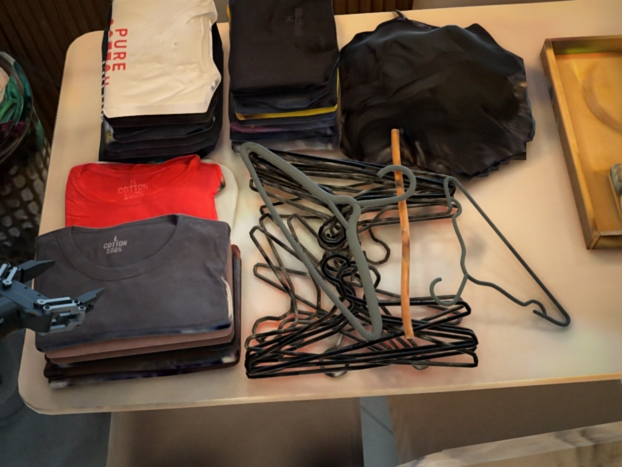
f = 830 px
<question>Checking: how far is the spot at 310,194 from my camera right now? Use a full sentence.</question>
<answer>The spot at 310,194 lies at roughly 4.7 feet from the camera.</answer>
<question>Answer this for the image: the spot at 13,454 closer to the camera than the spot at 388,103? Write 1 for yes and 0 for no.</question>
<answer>0</answer>
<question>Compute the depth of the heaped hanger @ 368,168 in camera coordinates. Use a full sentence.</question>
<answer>The distance from the camera to the heaped hanger @ 368,168 is 4.6 feet.</answer>
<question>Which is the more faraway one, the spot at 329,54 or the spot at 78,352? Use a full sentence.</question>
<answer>Comparing the spot at 78,352 and the spot at 329,54, the more distant object is the spot at 329,54.</answer>
